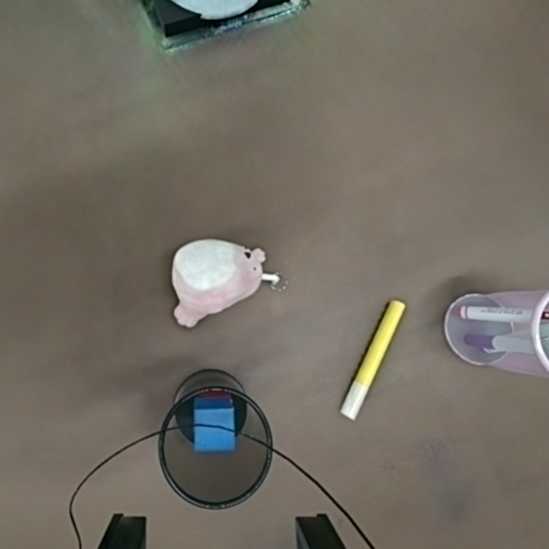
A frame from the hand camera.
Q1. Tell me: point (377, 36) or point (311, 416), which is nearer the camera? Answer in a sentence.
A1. Point (311, 416) is nearer the lens.

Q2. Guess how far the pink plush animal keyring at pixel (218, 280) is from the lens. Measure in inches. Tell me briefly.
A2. Maybe 10.6 inches.

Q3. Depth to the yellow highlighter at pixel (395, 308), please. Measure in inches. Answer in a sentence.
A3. It's about 14.7 inches away.

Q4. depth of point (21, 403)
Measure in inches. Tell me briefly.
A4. Looks like 10.3 inches.

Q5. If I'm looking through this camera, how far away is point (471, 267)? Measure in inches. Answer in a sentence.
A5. I'd say 16.5 inches.

